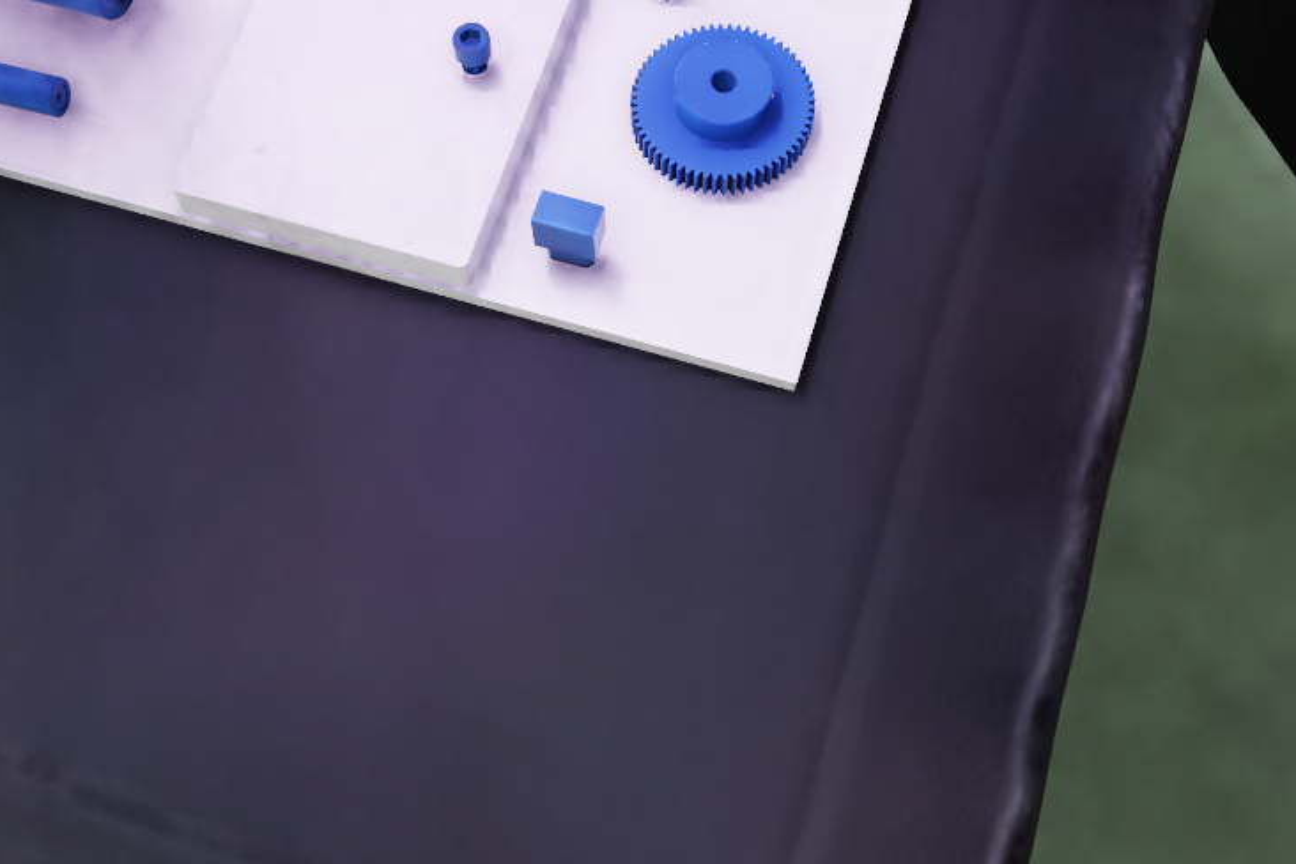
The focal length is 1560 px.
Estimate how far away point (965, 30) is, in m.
0.552
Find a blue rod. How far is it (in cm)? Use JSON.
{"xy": [50, 87], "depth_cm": 53.2}
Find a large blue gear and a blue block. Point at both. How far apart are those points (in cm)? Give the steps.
Large blue gear: at (702, 133), depth ≈ 51.9 cm
Blue block: at (572, 238), depth ≈ 49.6 cm
Difference across the image ≈ 5.8 cm
Depth difference = 51.9 - 49.6 = 2.3 cm
Straight-line distance = √(difference across the image² + depth difference²) = √(5.8² + 2.3²) = 6.2 cm
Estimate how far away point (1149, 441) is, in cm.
128.8
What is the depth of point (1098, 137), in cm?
53.0
